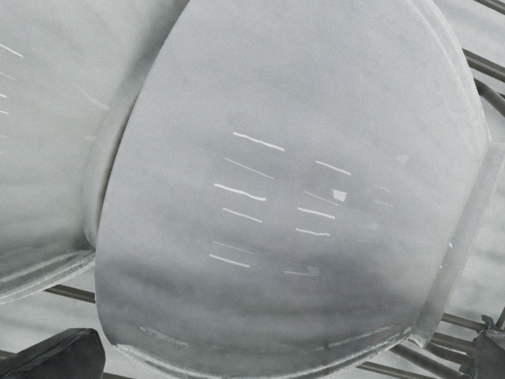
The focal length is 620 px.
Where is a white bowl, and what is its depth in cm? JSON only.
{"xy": [259, 160], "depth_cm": 10.8}
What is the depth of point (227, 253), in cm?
11.1
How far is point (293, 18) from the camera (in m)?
0.113
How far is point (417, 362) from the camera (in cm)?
17.3
